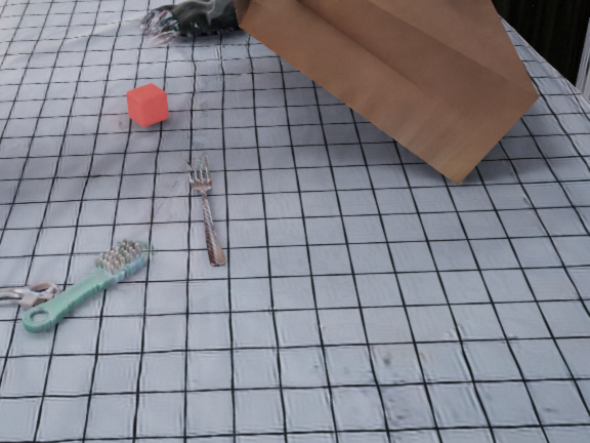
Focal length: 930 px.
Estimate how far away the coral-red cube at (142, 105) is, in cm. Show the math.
Actual span ≈ 5.1 cm
Edges: (128, 111), (166, 98)
Apparent span = √((166 - 128)² + (111 - 98)²) = 40 px
Depth = focal length × actual span / apparent span = 930 × 5.1 / 40 = 118.6 cm
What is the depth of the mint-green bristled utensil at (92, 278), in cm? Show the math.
Actual span ≈ 13.7 cm
Edges: (23, 326), (141, 246)
Apparent span = √((141 - 23)² + (326 - 246)²) = 143 px
Depth = focal length × actual span / apparent span = 930 × 13.7 / 143 = 89.1 cm
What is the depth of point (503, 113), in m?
0.927
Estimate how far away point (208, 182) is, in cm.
100.6
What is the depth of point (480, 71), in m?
0.903
